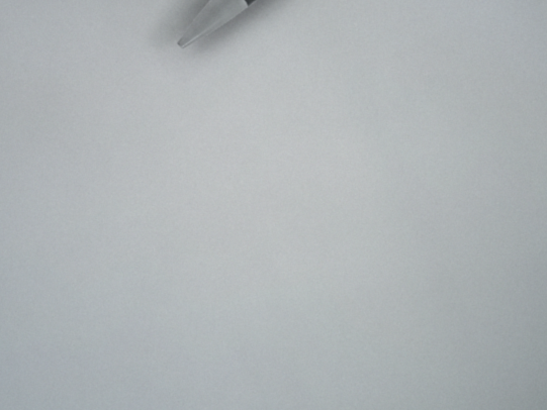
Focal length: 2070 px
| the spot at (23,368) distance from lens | 55.2 centimeters. |
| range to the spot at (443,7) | 57.1 centimeters. |
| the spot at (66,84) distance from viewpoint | 56.5 centimeters. |
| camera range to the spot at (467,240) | 56.0 centimeters. |
